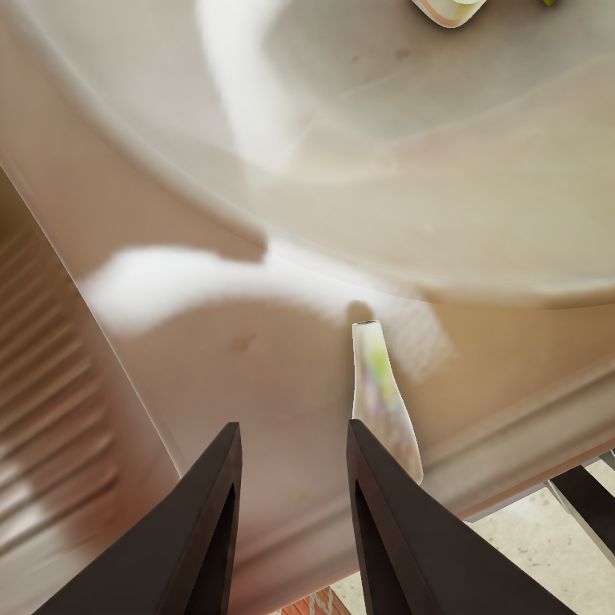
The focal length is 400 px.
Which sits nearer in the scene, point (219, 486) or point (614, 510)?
point (219, 486)

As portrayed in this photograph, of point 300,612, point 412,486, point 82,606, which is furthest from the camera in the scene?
point 300,612

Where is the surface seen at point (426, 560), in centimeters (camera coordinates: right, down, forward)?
(1.6, 3.5, 5.4)

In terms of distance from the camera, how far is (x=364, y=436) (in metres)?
0.093

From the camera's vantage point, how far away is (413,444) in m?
0.166

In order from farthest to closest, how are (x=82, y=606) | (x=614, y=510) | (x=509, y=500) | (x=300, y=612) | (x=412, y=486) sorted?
(x=300, y=612)
(x=509, y=500)
(x=614, y=510)
(x=412, y=486)
(x=82, y=606)

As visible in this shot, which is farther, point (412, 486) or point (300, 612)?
point (300, 612)

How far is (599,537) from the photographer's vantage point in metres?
0.455

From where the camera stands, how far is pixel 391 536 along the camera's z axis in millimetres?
65

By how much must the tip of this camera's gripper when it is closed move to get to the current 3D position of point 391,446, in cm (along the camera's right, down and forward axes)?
(3.7, 2.1, 5.2)

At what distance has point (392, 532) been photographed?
6.5 centimetres

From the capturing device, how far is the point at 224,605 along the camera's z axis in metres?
0.085

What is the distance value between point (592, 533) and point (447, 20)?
0.587 meters

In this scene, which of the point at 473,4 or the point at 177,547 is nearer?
the point at 177,547

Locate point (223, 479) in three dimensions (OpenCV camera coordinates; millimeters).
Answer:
(-17, 35, 81)

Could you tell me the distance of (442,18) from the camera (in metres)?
0.338

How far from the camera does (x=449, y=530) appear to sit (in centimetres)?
6.0

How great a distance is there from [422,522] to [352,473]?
0.039 meters

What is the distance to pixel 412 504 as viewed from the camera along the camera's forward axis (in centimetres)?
6.7

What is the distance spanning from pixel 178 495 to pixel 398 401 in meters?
0.114

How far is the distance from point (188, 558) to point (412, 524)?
3.4 cm

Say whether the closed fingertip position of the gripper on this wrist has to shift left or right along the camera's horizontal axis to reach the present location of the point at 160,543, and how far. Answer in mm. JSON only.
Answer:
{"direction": "left", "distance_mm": 18}

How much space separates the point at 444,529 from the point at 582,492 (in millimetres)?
599

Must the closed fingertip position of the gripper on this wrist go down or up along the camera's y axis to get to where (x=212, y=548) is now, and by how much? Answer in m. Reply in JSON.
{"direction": "down", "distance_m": 0.018}

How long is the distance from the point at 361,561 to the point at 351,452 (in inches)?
0.93

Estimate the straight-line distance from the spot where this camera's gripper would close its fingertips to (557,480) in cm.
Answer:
59.8

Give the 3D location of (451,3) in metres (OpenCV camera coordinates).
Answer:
(0.112, -0.237, 0.309)
